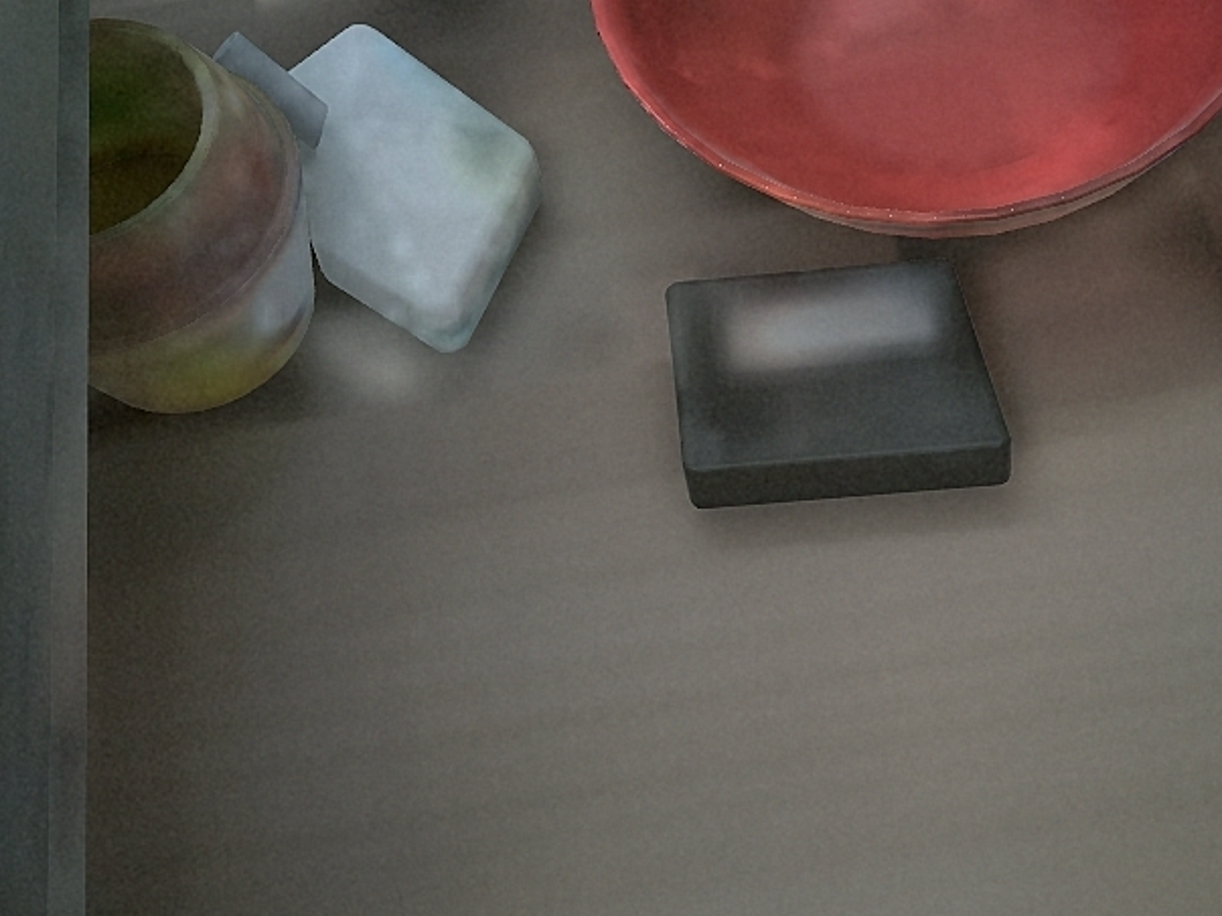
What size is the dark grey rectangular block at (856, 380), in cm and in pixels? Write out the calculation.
Real size ≈ 6.8 cm
Endpoints: (674, 397), (988, 369)
Apparent size = sqrt((988 - 674)^2 + (397 - 369)^2) = 315 px
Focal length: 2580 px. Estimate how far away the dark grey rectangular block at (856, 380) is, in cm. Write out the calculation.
Depth = focal length * real size / apparent size = 2580 * 6.8 / 315 = 55.7 cm
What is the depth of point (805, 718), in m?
0.546
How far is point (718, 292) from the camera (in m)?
0.573
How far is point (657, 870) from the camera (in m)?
0.532
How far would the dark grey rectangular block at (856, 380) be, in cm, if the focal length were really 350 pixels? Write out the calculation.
Depth = focal length * real size / apparent size = 350 * 6.8 / 315 = 7.6 cm
